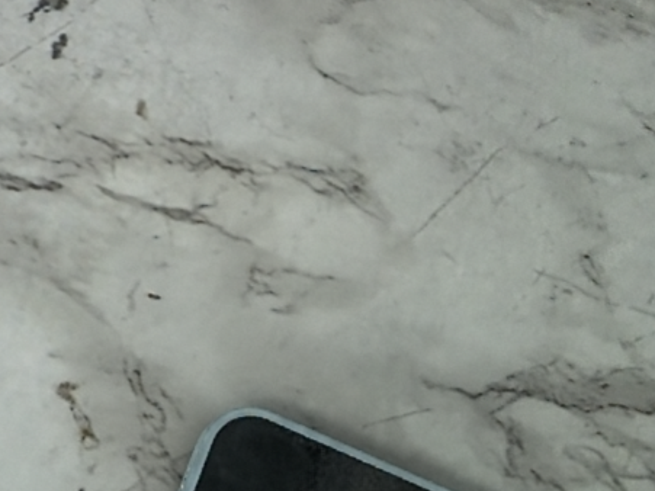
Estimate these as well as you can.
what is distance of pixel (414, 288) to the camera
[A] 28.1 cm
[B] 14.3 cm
A

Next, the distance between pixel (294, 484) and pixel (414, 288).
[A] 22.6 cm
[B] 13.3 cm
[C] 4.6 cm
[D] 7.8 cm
D

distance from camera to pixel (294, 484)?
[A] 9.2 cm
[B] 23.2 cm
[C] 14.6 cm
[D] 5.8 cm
B

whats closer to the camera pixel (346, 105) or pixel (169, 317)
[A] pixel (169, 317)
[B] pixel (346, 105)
A

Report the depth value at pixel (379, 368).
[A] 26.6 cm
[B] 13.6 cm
A

